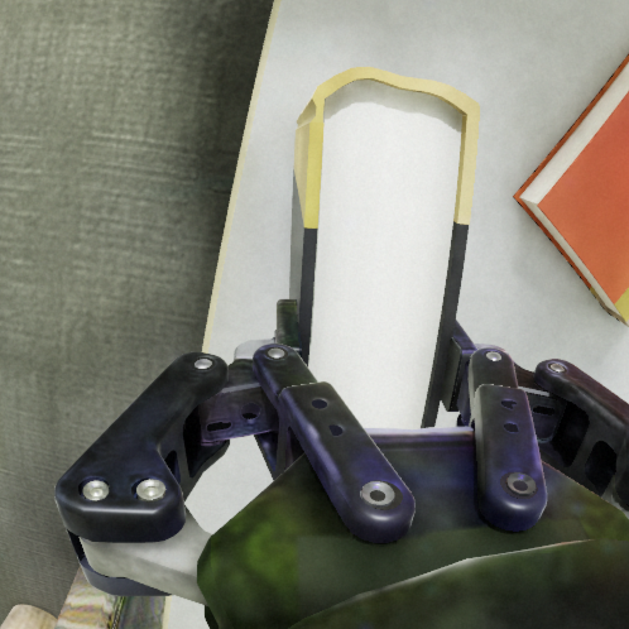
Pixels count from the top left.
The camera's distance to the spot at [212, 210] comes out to 80.0 centimetres.
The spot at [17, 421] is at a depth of 91.6 centimetres.
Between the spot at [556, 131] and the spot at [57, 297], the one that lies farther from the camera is the spot at [57, 297].
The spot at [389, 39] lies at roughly 33.0 centimetres from the camera.
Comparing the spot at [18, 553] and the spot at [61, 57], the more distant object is the spot at [18, 553].
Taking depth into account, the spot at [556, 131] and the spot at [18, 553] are 148.5 centimetres apart.
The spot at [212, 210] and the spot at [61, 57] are 39.1 centimetres apart.
